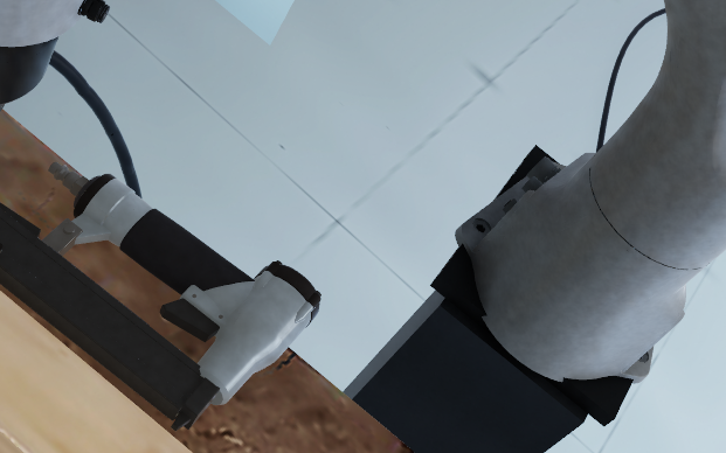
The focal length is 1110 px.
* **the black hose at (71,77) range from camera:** 102 cm.
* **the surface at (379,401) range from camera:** 95 cm.
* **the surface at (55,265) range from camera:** 70 cm.
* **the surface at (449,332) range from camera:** 87 cm.
